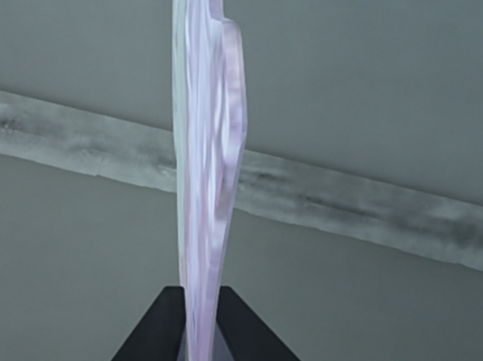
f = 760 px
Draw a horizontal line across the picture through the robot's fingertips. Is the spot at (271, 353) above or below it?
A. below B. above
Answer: A
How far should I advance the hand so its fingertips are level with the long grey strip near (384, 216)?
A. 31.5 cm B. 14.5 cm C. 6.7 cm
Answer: B
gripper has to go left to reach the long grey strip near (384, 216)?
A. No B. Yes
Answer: A
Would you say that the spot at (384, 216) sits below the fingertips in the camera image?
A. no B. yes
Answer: A
